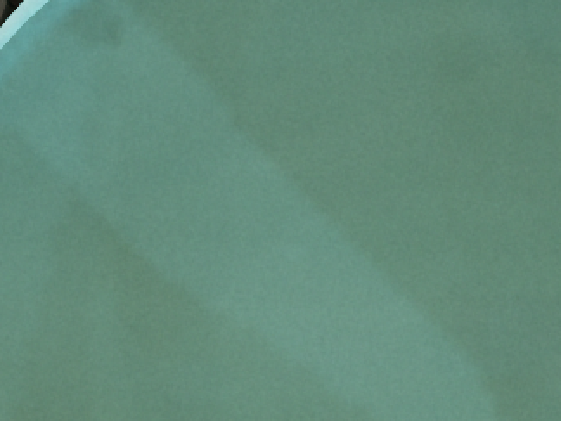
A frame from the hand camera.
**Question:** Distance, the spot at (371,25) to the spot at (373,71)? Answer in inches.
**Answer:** 0.1 inches

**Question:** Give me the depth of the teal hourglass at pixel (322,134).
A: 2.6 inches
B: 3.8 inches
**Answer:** B: 3.8 inches

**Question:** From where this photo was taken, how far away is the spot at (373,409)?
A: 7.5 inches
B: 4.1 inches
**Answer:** B: 4.1 inches

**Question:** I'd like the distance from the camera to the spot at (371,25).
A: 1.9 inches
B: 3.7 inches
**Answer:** B: 3.7 inches

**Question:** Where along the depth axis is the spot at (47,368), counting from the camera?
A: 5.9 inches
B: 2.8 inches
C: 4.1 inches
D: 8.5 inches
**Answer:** C: 4.1 inches

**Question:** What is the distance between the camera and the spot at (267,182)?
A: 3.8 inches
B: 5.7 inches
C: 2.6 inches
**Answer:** A: 3.8 inches

